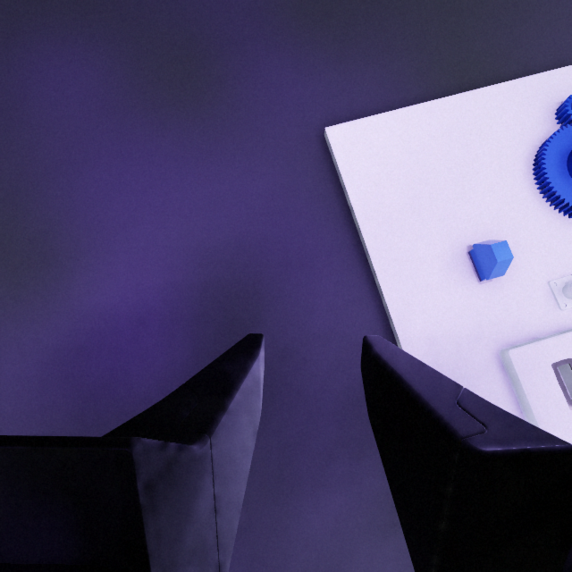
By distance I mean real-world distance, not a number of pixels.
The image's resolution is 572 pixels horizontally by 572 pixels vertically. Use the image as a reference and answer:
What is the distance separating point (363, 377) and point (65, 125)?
26.2cm

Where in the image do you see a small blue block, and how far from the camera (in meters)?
[494, 254], 0.209 meters

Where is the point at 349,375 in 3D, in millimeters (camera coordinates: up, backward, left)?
(-50, -226, -35)

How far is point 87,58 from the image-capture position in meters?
0.28

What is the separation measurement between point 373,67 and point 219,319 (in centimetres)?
19.8

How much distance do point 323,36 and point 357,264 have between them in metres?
0.17

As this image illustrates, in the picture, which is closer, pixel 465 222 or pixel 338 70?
pixel 465 222

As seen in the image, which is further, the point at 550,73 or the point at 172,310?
the point at 550,73

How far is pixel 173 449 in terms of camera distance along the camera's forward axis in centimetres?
4.5

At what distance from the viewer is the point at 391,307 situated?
0.749 ft

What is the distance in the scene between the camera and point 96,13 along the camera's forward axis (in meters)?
0.29

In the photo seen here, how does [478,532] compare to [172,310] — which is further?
[172,310]

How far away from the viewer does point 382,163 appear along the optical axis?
25.0 centimetres

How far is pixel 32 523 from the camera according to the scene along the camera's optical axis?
0.127 ft

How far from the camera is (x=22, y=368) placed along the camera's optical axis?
22.8 cm

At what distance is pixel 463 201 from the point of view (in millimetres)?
244

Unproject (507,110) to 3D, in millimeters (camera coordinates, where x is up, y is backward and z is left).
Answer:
(112, -259, -141)

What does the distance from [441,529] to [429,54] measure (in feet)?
0.98
